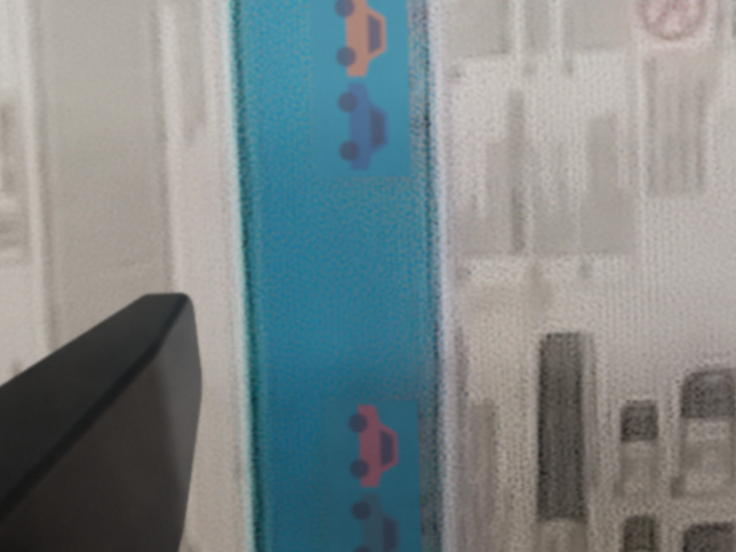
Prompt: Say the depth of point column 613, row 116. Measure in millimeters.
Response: About 196 mm.

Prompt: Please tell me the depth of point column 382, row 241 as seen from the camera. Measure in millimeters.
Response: Roughly 203 mm.

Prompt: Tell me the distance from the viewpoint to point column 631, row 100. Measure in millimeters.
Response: 196 mm or so.

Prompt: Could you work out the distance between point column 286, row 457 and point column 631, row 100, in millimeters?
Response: I'd say 83 mm.

